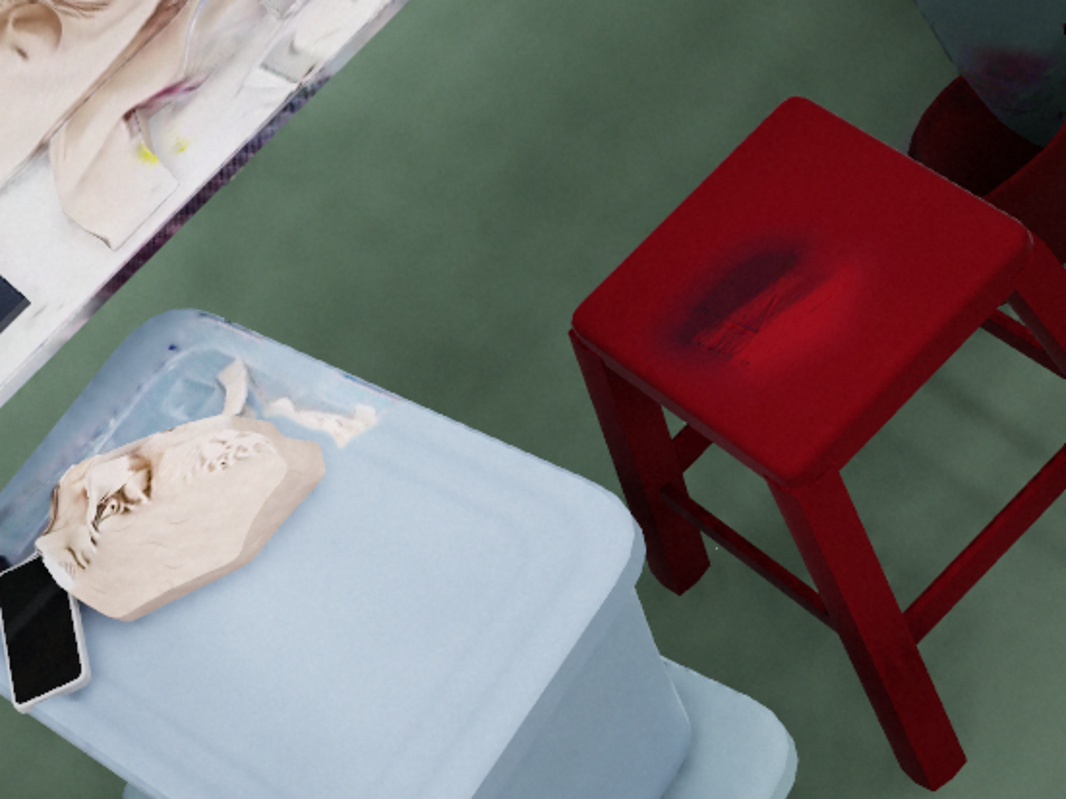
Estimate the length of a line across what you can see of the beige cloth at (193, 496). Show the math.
True size ≈ 24.0 cm
Edges: (52, 575), (296, 439)
Size in the image = √((296 − 52)² + (575 − 439)²) = 279 px
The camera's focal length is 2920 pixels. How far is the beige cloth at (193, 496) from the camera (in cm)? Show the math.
Depth = focal length × true size / size in the image = 2920 × 24.0 / 279 = 251.2 cm
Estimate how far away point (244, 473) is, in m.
2.430
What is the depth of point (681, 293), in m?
2.637
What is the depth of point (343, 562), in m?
2.392
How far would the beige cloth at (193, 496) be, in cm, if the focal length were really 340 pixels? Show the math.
Depth = focal length × true size / size in the image = 340 × 24.0 / 279 = 29.2 cm
